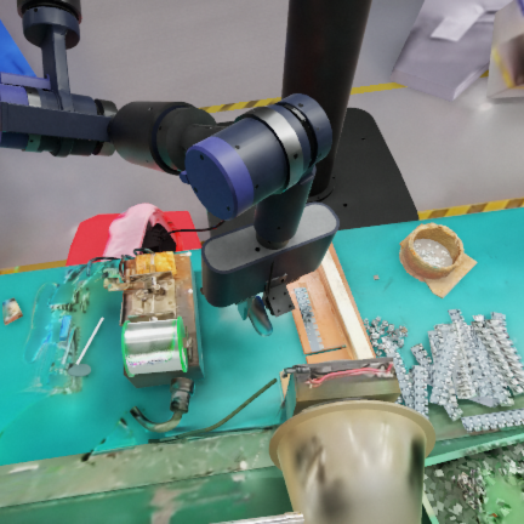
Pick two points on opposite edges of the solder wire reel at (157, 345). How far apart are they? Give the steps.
Real size ≈ 7.1 cm
Edges: (122, 349), (183, 343)
Apparent size = √((183 - 122)² + (349 - 343)²) = 61 px
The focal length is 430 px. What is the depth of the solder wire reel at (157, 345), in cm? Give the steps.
Depth = focal length × real size / apparent size = 430 × 7.1 / 61 = 50.0 cm
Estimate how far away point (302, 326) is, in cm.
65.1
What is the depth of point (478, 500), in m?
0.529
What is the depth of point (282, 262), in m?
0.474
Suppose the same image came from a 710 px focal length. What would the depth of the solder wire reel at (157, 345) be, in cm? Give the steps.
Depth = focal length × real size / apparent size = 710 × 7.1 / 61 = 82.6 cm
